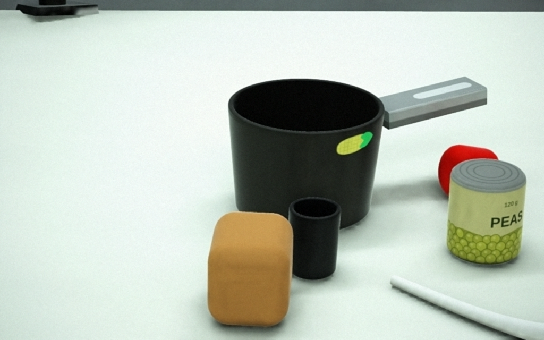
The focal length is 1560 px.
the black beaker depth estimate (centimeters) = 87.9
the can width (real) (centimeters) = 4.4
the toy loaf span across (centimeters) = 4.5
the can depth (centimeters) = 89.6
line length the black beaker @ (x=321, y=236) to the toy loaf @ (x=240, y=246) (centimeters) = 7.1
